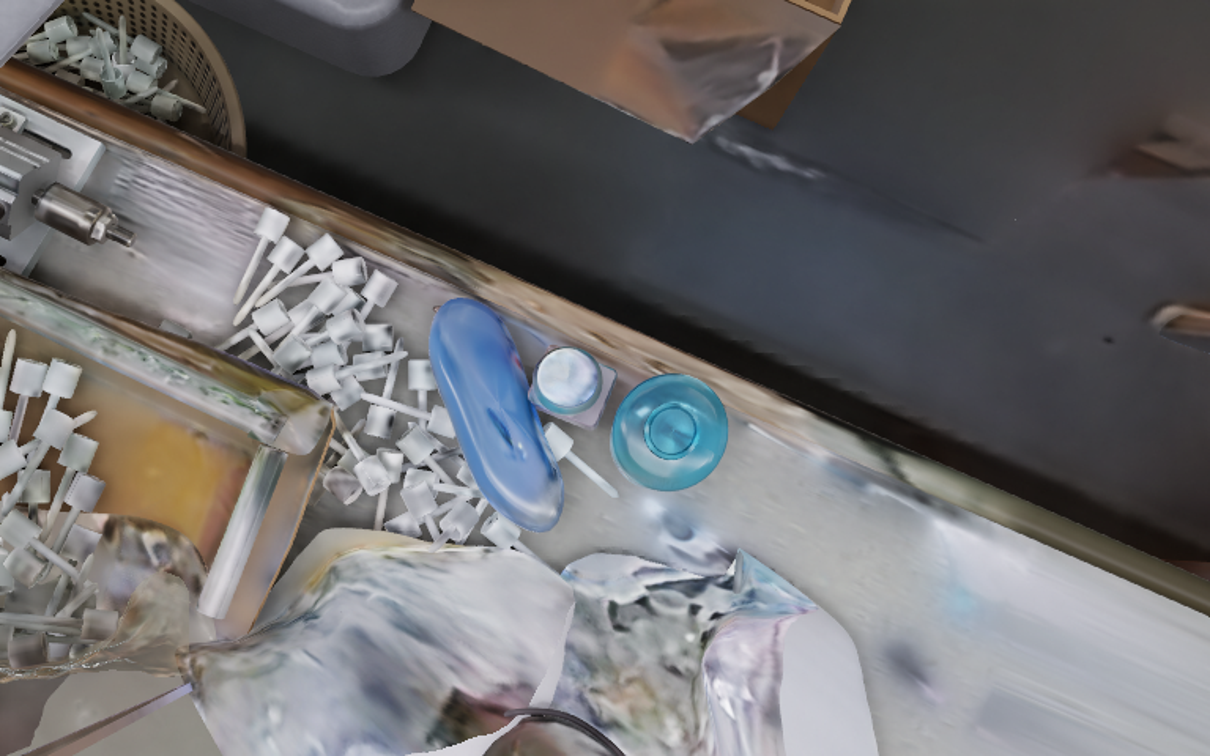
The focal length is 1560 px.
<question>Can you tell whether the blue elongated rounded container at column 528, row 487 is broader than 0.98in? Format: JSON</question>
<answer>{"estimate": true}</answer>
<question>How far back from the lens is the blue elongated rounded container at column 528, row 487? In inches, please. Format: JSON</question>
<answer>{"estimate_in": 42.3}</answer>
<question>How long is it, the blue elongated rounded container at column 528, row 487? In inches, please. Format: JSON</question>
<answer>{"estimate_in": 7.0}</answer>
